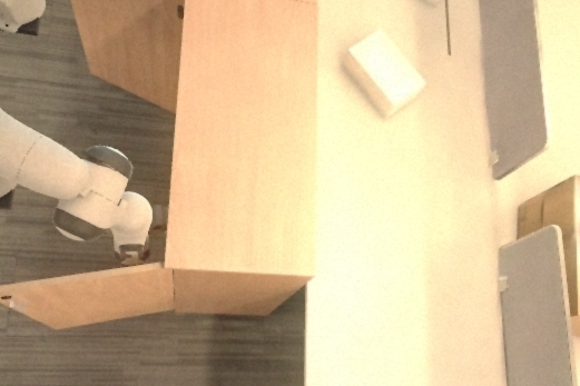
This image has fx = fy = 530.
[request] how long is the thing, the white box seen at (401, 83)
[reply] I'd put the white box seen at (401, 83) at 0.26 m.
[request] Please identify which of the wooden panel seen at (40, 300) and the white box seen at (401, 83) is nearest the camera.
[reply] The nearer one is the wooden panel.
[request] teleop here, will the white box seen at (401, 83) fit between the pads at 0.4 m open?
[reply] yes
